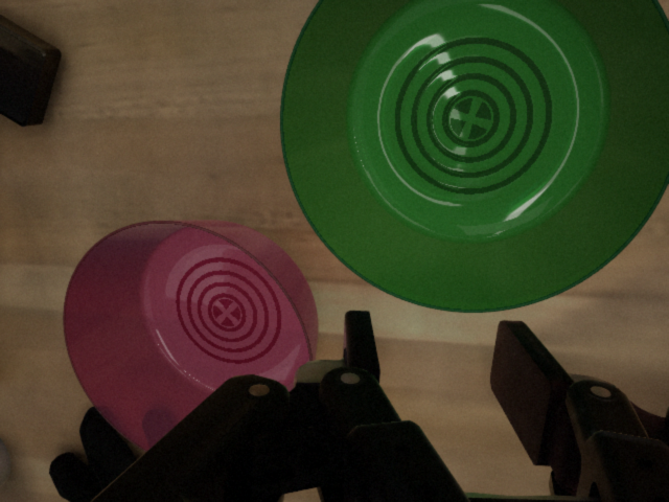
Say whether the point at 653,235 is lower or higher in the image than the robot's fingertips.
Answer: Higher
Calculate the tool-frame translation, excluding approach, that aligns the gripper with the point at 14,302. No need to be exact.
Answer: Left by 21 centimeters and down by 5 centimeters
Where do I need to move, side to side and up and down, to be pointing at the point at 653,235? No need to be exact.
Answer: Right by 10 centimeters and up by 1 centimeter
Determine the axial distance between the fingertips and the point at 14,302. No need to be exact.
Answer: 16 centimeters
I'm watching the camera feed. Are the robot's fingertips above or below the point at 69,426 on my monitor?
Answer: Above
